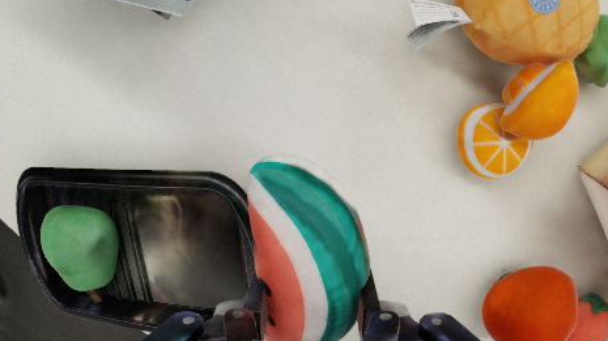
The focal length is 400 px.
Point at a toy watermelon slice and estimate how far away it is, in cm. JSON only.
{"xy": [323, 280], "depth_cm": 15.1}
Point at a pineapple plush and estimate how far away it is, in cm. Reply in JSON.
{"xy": [543, 16], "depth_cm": 19.7}
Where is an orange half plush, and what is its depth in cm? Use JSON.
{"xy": [556, 86], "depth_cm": 19.7}
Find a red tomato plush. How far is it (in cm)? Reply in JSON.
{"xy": [519, 301], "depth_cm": 24.8}
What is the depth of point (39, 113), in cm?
31.6
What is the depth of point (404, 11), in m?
0.278
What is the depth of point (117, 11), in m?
0.295
